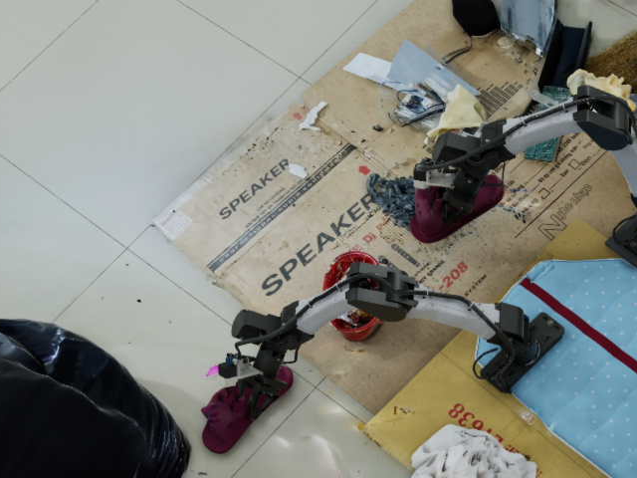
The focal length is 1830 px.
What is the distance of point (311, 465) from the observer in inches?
153.07

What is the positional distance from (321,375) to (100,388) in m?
0.492

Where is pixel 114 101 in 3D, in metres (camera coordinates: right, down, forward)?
(-0.502, -0.340, 4.505)

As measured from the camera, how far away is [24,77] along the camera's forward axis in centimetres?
459.7

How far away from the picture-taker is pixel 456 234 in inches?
162.35

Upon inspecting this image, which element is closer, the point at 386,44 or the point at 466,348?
the point at 466,348

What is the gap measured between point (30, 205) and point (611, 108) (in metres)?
1.463

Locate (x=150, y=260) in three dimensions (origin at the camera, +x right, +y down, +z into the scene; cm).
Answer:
(-38.9, 5.0, 423.7)

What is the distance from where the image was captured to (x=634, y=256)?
13.041 feet

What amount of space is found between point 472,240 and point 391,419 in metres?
0.474

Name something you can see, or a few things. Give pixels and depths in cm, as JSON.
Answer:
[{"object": "blue-grey flat sheet", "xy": [417, 75], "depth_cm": 429.5}, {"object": "black rag", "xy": [470, 16], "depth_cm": 440.8}, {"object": "black tray", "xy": [556, 63], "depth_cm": 432.4}]

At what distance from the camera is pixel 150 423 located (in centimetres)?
384.9

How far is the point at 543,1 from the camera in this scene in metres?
4.432

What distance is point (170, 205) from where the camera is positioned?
4.302 m

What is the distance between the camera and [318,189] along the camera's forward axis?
13.955ft

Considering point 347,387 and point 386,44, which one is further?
point 386,44

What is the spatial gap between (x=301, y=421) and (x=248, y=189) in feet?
2.055

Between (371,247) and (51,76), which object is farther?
(51,76)
